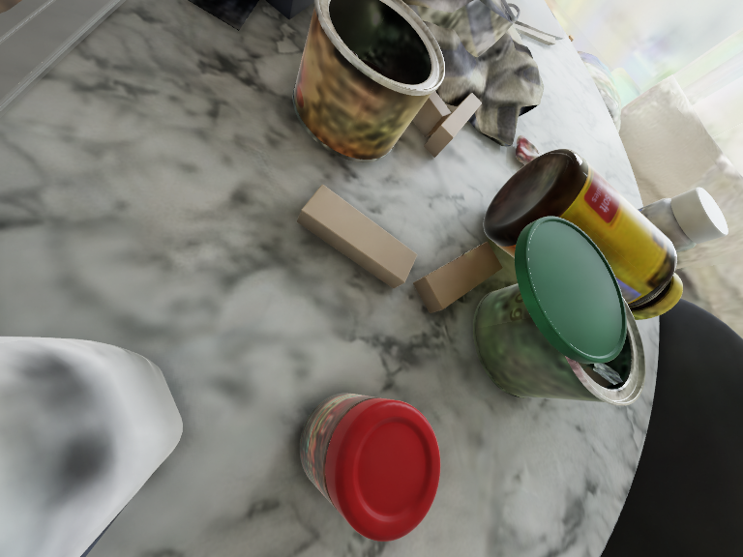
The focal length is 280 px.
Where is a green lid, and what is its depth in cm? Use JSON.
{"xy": [577, 290], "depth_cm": 16.1}
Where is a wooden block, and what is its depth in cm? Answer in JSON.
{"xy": [457, 276], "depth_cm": 19.9}
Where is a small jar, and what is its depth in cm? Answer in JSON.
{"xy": [332, 411], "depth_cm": 12.5}
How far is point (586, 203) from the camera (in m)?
0.186
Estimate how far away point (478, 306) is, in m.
0.217
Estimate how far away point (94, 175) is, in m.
0.136
